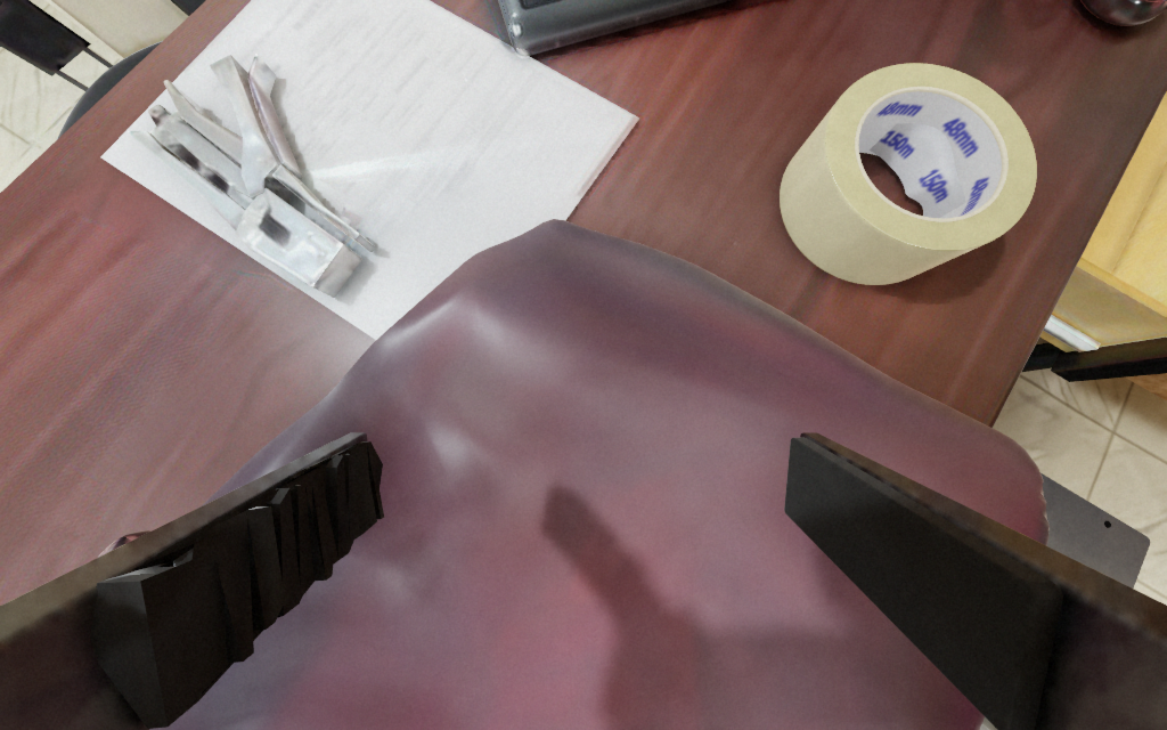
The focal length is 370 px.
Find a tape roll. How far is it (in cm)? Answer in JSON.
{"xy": [986, 160], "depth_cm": 20.3}
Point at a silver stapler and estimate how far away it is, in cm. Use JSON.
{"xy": [244, 189], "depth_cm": 22.3}
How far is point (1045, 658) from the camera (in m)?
0.04
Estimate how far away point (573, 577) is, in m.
0.15
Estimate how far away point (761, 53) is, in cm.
26.1
